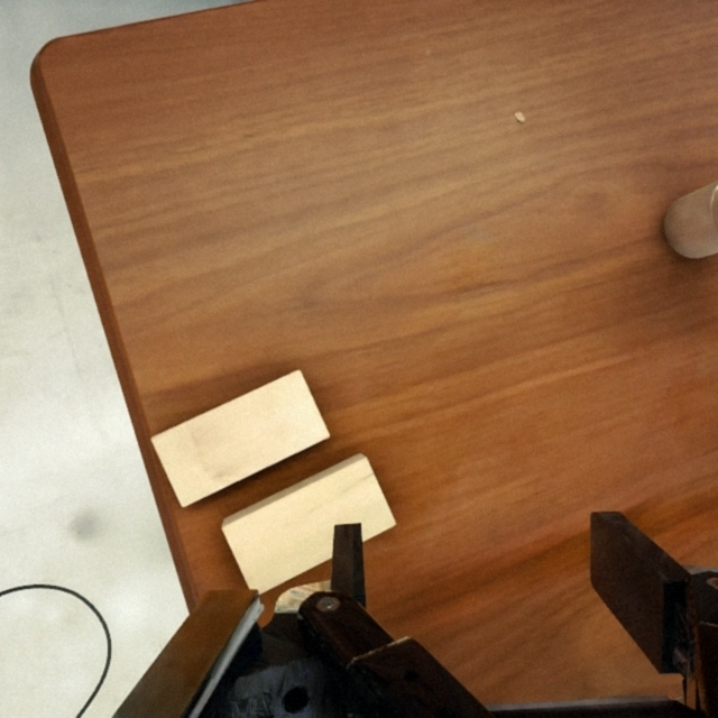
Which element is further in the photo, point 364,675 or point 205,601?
point 205,601

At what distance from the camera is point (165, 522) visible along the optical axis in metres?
0.239

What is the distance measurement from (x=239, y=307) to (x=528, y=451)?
0.445 feet

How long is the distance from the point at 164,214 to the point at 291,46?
0.289 feet

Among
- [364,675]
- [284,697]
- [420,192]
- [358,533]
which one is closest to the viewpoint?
[364,675]

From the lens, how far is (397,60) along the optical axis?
0.831 ft

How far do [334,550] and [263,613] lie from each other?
0.112 meters

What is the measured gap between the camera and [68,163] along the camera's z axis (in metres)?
0.231

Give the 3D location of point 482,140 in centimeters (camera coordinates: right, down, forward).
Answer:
(5.4, -9.5, 25.8)

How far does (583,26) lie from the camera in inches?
10.55

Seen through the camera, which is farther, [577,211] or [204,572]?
[577,211]

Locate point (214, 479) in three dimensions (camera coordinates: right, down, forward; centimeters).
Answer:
(-5.3, 4.4, 21.9)

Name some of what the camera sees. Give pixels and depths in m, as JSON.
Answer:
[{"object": "small cylinder", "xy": [698, 241], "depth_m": 0.254}, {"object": "wooden block", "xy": [257, 535], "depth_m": 0.221}]

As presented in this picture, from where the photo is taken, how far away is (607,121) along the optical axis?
267mm

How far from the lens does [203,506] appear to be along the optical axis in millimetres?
232

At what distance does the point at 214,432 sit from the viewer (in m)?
0.219

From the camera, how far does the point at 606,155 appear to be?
10.50 inches

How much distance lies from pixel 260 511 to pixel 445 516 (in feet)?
0.255
